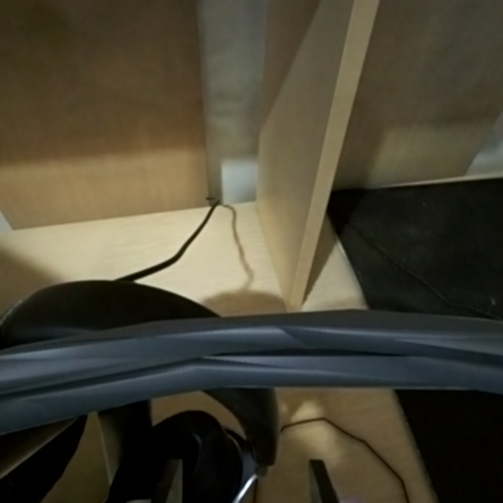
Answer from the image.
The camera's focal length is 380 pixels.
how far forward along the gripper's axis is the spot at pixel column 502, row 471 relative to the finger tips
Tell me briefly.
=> 0.255m or so.
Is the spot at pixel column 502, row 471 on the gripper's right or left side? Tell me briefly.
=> Right.
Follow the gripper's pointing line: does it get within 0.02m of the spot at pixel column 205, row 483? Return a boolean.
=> false
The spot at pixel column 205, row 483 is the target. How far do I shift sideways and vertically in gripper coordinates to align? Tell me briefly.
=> The gripper should go 0.028m left and 0.047m down.
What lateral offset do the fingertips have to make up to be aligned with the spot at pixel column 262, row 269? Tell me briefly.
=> From here, 0.019m right.
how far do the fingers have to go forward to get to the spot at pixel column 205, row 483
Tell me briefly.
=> About 0.079m.
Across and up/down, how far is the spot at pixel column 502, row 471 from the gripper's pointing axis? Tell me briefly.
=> It's 0.286m right and 0.132m down.
